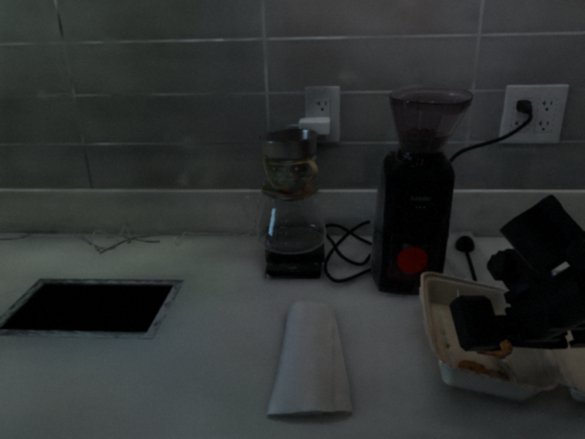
The distance between the camera and the surface at [454, 190] comes out to 42.7 in.
The camera's distance to the glass coffee carafe at [293, 231] is greater than its distance to the surface at [245, 358] by 8.3 in.
The range from the camera to the white folded paper towel at [307, 337] is 30.2 in.
The vector from the black coffee grinder at [410, 179] to the white folded paper towel at [307, 337] has a length of 12.0 in.
The depth gap between the black coffee grinder at [410, 179] and the farther black kitchen scale at [313, 265] is 5.3 in.
